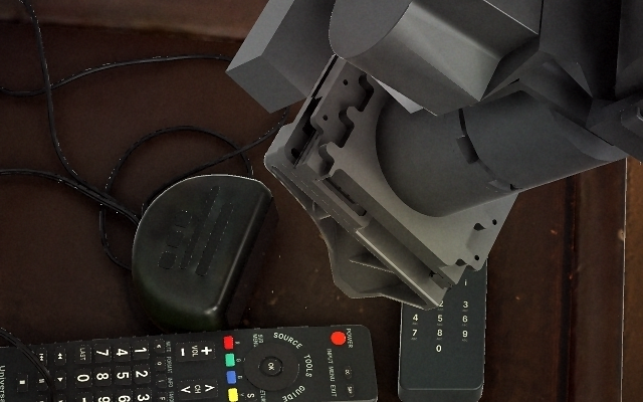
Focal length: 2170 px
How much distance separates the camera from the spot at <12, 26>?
The depth is 52.2 in.
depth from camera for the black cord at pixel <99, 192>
49.3 in, roughly.
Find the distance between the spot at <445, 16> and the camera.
About 30.8 in from the camera.
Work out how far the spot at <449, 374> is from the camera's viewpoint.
Roughly 46.3 in.
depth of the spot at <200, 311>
Maybe 46.2 in.
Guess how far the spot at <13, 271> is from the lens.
Roughly 48.4 in.
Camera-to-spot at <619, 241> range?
About 47.8 in from the camera.
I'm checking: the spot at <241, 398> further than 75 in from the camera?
No
